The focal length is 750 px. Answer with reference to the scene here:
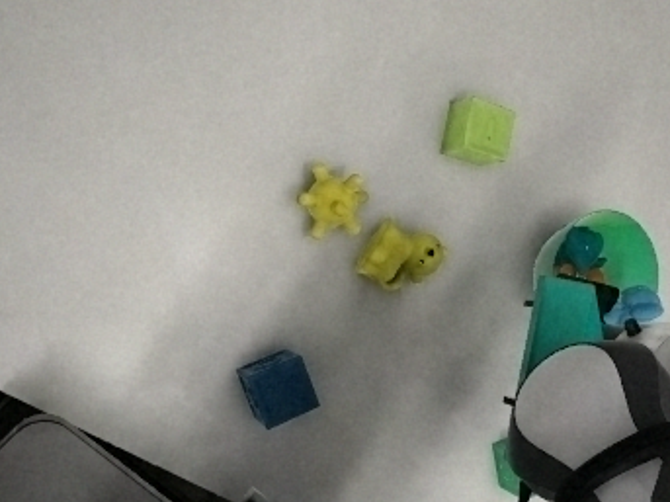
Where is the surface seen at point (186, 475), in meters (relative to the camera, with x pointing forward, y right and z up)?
(0.732, -0.140, -0.216)

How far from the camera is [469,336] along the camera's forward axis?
82.8 centimetres

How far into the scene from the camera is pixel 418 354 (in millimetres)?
809

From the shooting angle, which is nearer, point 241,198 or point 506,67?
point 241,198

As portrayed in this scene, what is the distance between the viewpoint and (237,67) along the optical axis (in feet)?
2.45

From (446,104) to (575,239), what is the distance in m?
0.20

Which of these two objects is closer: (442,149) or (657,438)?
(657,438)

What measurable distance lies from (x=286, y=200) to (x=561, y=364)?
0.43 m

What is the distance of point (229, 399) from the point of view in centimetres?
74.5

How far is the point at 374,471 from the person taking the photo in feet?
2.60

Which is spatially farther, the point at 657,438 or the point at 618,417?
the point at 618,417

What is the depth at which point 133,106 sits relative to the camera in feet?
2.36

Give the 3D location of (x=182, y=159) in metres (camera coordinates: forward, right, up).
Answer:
(0.732, -0.139, 0.084)

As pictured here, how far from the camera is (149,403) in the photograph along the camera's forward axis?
72.2 centimetres

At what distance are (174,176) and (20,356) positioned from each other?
20.6 centimetres

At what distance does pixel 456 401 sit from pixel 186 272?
1.061 ft

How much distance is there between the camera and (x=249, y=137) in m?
0.75
